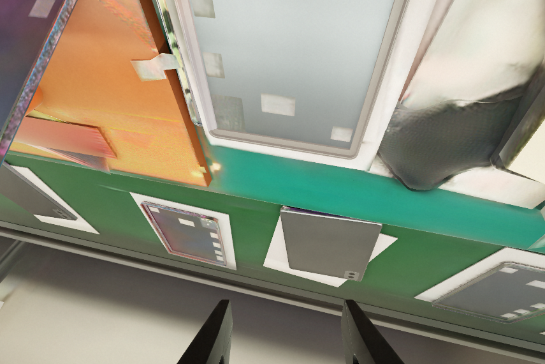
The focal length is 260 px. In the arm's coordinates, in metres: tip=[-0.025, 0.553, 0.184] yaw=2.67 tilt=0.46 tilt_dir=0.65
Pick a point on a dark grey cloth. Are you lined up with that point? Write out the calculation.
Dark grey cloth: pixel (429, 154)
Going straight down, the gripper lands at: (332, 57)
Error right in the image ≈ 0.108 m
Error up in the image ≈ -0.084 m
Image right, in the arm's axes = (cos(yaw), sin(yaw)) = (cos(2.67), sin(2.67)) = (-0.891, 0.454)
Image up, in the arm's axes = (-sin(yaw), cos(yaw)) = (-0.454, -0.891)
Move = error right × image right + error up × image up = 0.108 × (-0.891, 0.454) + (-0.084) × (-0.454, -0.891) = (-0.058, 0.124) m
Goal = tip + move = (-0.025, 0.553) + (-0.058, 0.124) = (-0.083, 0.677) m
Distance to move = √((-0.058)² + 0.124²) = 0.137 m
Lined up (within 0.02 m)? 0.137 ≥ 0.02, so no
